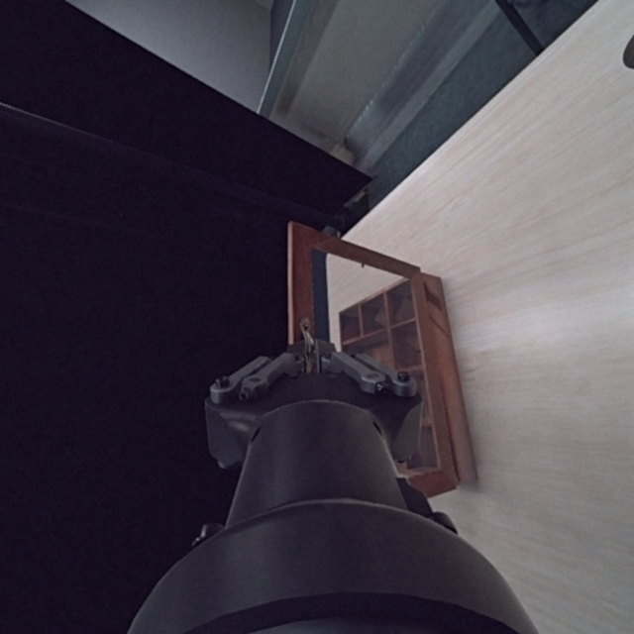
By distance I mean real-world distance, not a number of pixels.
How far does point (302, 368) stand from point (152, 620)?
12.8 cm

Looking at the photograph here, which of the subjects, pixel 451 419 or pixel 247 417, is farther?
pixel 451 419

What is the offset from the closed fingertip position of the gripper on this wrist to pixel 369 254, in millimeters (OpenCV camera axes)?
(66, -93, 83)

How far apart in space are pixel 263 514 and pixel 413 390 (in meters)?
0.088

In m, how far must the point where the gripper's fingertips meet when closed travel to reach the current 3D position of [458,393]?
0.225

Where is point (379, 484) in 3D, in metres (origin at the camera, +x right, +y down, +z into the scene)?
(0.014, 0.037, 0.061)

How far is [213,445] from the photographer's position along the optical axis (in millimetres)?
114

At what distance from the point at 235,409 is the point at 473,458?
0.333 metres

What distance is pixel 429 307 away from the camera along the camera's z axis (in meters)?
0.365

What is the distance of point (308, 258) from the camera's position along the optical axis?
0.866 feet

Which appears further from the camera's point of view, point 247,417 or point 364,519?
point 247,417

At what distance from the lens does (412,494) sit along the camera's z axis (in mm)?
65

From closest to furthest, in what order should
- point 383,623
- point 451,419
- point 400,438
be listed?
point 383,623, point 400,438, point 451,419

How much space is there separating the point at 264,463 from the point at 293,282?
0.622 ft

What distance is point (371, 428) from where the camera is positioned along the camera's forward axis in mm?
87

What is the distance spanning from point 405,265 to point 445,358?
0.128 m

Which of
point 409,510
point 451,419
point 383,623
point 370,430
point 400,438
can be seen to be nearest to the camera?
point 383,623

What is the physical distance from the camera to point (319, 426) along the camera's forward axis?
0.252 ft

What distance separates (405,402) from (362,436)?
0.142ft

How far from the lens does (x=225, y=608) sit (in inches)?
1.22

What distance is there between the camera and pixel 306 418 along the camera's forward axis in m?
0.081

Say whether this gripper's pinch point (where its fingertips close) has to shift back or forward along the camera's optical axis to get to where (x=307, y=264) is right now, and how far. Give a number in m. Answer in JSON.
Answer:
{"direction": "forward", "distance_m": 0.028}

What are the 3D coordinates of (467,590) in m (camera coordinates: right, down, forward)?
(0.019, 0.034, 0.034)

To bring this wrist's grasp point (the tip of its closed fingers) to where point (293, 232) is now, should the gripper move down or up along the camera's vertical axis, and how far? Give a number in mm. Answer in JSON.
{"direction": "up", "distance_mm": 102}

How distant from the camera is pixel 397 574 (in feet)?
0.108

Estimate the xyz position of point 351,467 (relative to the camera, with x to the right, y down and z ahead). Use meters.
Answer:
(0.008, 0.034, 0.063)

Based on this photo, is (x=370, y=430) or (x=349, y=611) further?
(x=370, y=430)
